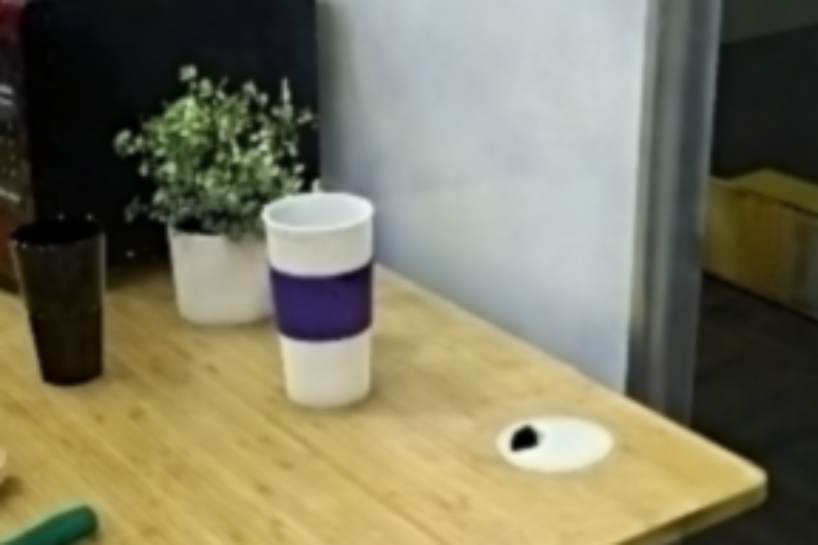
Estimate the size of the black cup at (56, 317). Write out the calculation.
True size ≈ 14.3 cm
Endpoints: (56, 216), (56, 386)
Size in pixels = 386 − 216 = 170 px
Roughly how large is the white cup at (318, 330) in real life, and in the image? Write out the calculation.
True size ≈ 17.6 cm
Endpoints: (318, 193), (318, 408)
Size in pixels = 408 − 193 = 215 px
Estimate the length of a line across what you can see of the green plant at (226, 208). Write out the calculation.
True size ≈ 20.7 cm
Endpoints: (205, 102), (250, 323)
Size in pixels = √((250 − 205)² + (323 − 102)²) = 226 px
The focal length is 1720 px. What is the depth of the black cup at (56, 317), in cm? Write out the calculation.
Distance from the camera = focal length × true size / size in pixels = 1720 × 14.3 / 170 = 144.7 cm
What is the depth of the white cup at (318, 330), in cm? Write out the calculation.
Distance from the camera = focal length × true size / size in pixels = 1720 × 17.6 / 215 = 140.8 cm
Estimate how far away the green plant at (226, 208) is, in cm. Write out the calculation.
Distance from the camera = focal length × true size / size in pixels = 1720 × 20.7 / 226 = 157.5 cm
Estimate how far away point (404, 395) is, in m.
1.425
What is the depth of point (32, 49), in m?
1.517
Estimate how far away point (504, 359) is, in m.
1.491
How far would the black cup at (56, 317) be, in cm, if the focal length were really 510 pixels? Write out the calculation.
Distance from the camera = focal length × true size / size in pixels = 510 × 14.3 / 170 = 42.9 cm
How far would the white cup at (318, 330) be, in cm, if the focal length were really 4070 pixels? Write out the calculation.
Distance from the camera = focal length × true size / size in pixels = 4070 × 17.6 / 215 = 333.2 cm
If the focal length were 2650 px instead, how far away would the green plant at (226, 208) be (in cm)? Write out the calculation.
Distance from the camera = focal length × true size / size in pixels = 2650 × 20.7 / 226 = 242.7 cm
